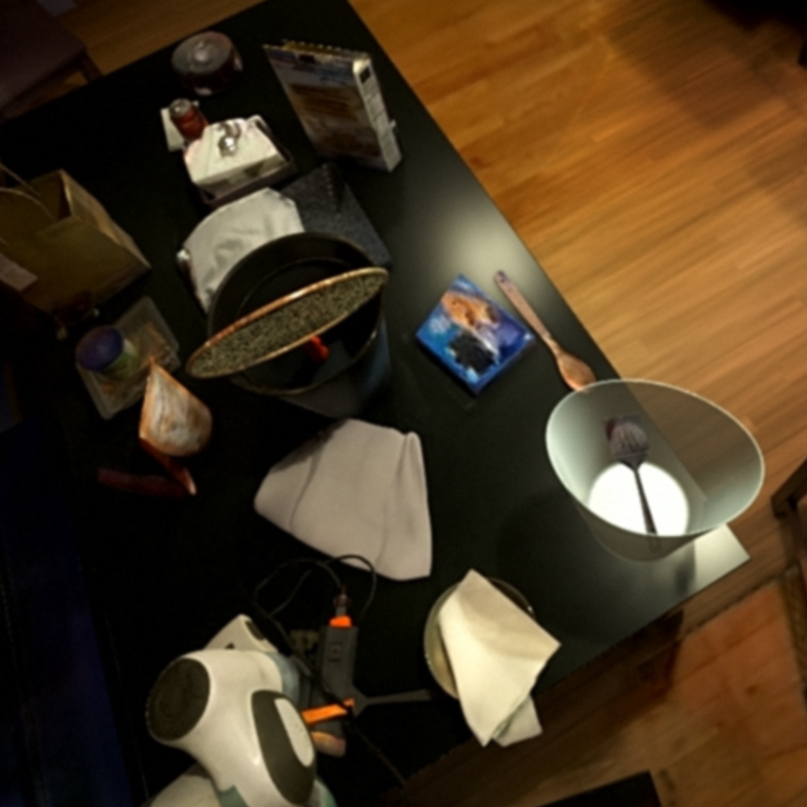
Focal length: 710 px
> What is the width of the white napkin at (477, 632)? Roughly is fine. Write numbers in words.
fifteen centimetres
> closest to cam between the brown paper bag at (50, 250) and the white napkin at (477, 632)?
the white napkin
